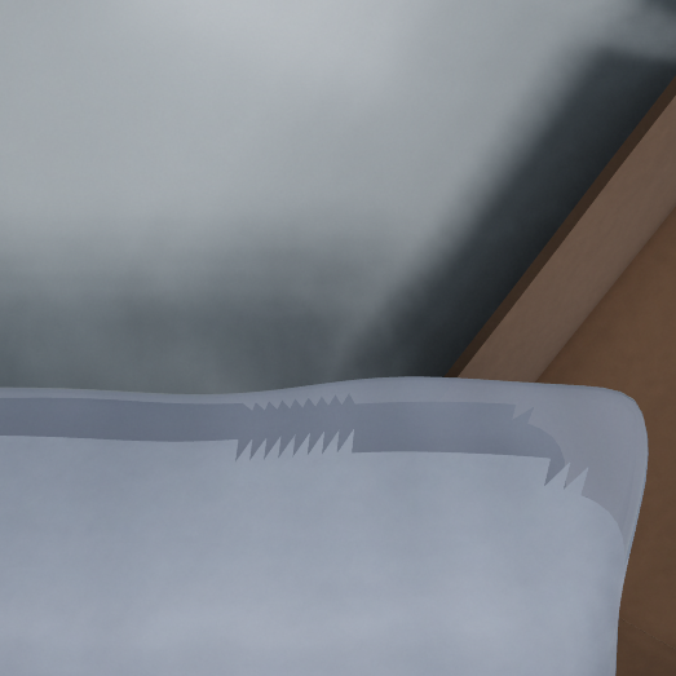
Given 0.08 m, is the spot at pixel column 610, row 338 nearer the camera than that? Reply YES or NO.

NO

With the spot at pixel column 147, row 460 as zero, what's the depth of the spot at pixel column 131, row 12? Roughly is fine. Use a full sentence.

Along the optical axis, the spot at pixel column 131, row 12 is offset behind the spot at pixel column 147, row 460 by 0.07 m.

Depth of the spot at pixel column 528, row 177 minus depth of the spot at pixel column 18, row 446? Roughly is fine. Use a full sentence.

Taking the spot at pixel column 18, row 446 as the reference, the spot at pixel column 528, row 177 is farther away by 0.09 m.

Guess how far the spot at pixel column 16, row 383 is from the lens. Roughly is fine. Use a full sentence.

The camera is separated from the spot at pixel column 16, row 383 by 0.16 m.

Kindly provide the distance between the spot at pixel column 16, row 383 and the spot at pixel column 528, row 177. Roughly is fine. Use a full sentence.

The spot at pixel column 528, row 177 lies at a distance from the spot at pixel column 16, row 383 of about 0.11 m.

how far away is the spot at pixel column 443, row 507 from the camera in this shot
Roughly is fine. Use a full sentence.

The distance between the lens and the spot at pixel column 443, row 507 is 0.06 m.

